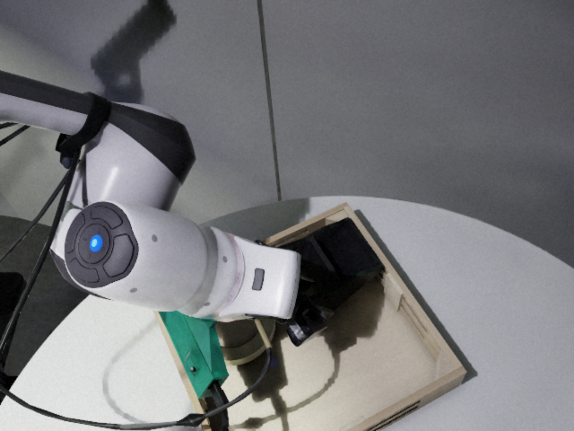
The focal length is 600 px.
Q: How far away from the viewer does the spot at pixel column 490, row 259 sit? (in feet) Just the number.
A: 2.7
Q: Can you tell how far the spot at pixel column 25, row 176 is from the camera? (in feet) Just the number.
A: 6.4
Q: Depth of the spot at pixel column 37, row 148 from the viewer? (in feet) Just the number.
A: 5.8
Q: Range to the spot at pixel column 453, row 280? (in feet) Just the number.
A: 2.7
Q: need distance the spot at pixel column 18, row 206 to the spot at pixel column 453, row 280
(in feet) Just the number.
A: 5.9
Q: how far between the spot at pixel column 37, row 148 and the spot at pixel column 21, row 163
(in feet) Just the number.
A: 0.5
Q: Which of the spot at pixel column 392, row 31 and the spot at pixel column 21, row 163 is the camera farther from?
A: spot at pixel column 21, row 163
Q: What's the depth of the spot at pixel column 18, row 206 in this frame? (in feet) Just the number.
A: 7.1
